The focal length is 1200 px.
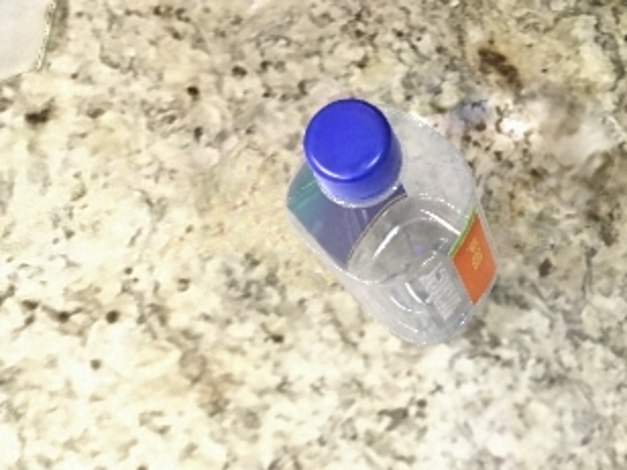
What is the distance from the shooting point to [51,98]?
0.64 m

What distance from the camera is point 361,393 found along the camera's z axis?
553 millimetres

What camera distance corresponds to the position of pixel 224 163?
0.60m

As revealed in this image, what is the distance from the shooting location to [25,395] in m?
0.59

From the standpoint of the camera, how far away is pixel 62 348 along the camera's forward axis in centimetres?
59.5

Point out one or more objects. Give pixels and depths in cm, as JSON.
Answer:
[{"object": "blue capped water bottle", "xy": [436, 222], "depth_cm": 42.7}]

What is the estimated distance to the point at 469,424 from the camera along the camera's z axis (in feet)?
1.76

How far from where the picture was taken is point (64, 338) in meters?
0.60
